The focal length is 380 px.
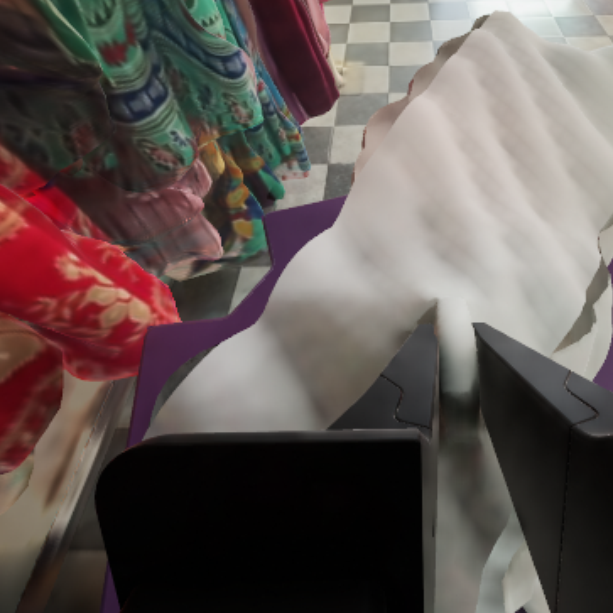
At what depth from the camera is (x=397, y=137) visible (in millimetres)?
140

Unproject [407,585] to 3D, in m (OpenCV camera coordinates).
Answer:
(0.010, 0.024, 0.040)

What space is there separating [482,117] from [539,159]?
31 mm

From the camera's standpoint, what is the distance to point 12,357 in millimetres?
370

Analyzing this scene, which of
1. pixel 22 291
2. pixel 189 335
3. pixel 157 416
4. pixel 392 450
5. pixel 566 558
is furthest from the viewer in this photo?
pixel 189 335

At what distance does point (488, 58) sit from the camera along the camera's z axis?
0.462 ft

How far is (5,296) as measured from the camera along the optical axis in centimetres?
29.1

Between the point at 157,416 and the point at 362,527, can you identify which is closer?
the point at 362,527

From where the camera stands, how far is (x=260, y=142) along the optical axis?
27.80 inches

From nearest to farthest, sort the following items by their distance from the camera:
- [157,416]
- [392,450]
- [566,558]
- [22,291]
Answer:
1. [392,450]
2. [566,558]
3. [157,416]
4. [22,291]

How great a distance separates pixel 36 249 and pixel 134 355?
147 millimetres

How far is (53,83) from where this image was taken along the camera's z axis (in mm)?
285

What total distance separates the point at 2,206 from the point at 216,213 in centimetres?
43.4

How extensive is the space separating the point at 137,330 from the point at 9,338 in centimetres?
8.3

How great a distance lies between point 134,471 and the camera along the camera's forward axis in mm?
41

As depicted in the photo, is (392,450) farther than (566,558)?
No

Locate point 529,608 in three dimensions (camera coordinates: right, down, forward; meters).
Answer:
(0.123, 0.155, 0.221)

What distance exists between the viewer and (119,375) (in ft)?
1.452

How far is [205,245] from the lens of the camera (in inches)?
24.23

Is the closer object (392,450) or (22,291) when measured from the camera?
(392,450)

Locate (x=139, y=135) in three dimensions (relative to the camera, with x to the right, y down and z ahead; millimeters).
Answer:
(-160, -179, 397)

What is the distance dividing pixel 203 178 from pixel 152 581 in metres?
0.575

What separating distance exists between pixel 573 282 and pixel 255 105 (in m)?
0.471
